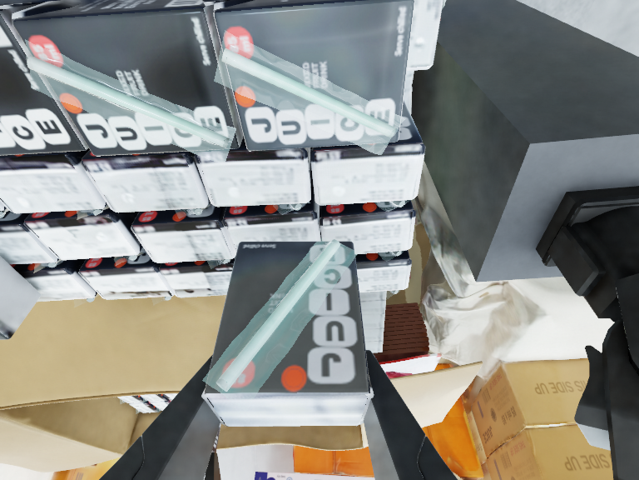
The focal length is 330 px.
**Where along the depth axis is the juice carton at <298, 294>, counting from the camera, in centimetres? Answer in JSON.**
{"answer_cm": 11.0}

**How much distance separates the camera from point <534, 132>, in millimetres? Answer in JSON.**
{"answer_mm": 209}

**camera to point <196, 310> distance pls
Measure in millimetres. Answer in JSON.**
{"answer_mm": 303}

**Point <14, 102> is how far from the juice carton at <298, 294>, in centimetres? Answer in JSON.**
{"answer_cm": 12.2}

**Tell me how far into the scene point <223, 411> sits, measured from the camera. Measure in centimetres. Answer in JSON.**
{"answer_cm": 10.0}

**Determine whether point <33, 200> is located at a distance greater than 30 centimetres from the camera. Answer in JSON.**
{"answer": false}

